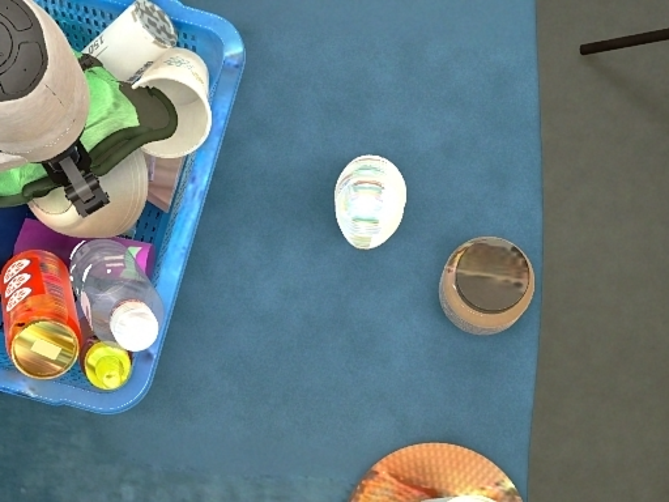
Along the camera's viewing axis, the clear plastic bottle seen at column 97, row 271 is one hundred twenty-three centimetres out.
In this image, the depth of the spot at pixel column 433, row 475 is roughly one hundred thirty-three centimetres.
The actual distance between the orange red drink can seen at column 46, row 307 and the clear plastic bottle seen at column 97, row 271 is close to five centimetres.
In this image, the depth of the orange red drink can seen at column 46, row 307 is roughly one hundred twenty-two centimetres.
